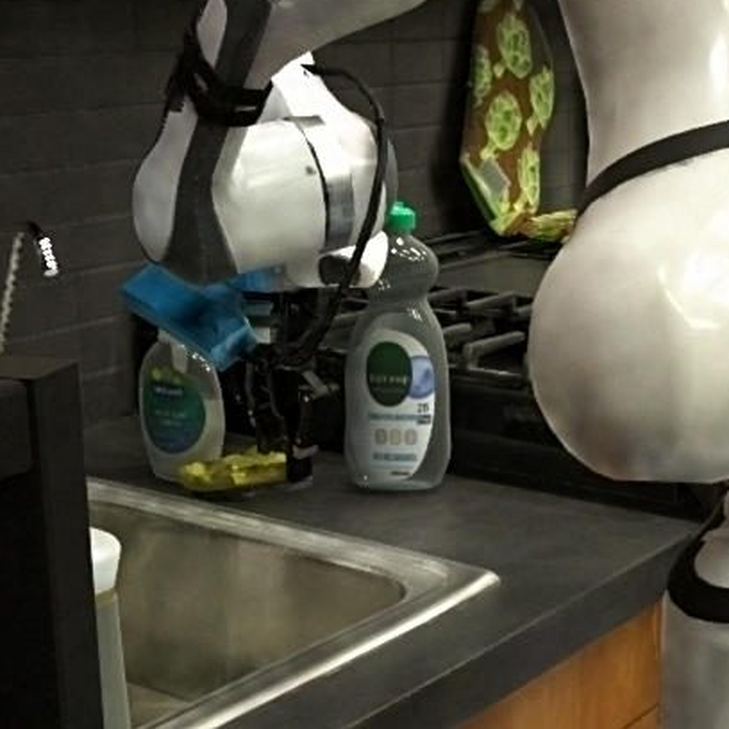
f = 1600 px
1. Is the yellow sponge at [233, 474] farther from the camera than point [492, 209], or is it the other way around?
Point [492, 209]
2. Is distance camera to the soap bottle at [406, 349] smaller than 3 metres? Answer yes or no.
Yes
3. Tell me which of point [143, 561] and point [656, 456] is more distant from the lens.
Point [143, 561]
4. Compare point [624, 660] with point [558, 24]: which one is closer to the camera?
Point [624, 660]
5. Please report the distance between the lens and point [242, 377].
1.33 metres
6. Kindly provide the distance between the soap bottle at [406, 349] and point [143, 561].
0.27 metres
